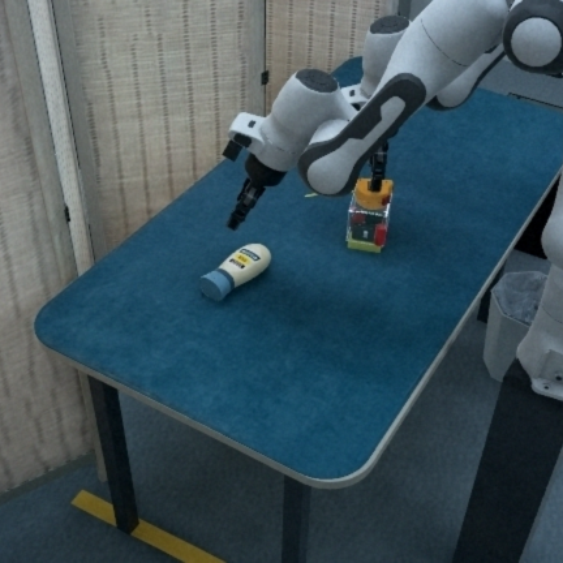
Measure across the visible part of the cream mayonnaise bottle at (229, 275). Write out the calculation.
Physical size ≈ 16.1 cm
Edges: (204, 294), (267, 248)
Apparent size = √((267 − 204)² + (294 − 248)²) = 78 px
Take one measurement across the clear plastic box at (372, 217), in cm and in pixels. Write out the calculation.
Physical size ≈ 8.5 cm
Edges: (348, 214), (388, 220)
Apparent size = √((388 − 348)² + (220 − 214)²) = 40 px
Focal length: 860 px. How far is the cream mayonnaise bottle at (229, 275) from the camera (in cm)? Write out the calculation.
Distance = focal length × physical size / apparent size = 860 × 16.1 / 78 = 177.5 cm
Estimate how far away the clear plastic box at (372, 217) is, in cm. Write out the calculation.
Distance = focal length × physical size / apparent size = 860 × 8.5 / 40 = 182.8 cm
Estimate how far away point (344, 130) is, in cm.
132.9
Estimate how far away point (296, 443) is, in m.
1.438
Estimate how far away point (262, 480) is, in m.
2.238
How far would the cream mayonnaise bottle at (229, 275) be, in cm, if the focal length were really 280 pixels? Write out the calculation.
Distance = focal length × physical size / apparent size = 280 × 16.1 / 78 = 57.8 cm
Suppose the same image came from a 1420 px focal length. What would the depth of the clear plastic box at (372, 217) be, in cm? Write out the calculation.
Distance = focal length × physical size / apparent size = 1420 × 8.5 / 40 = 301.8 cm
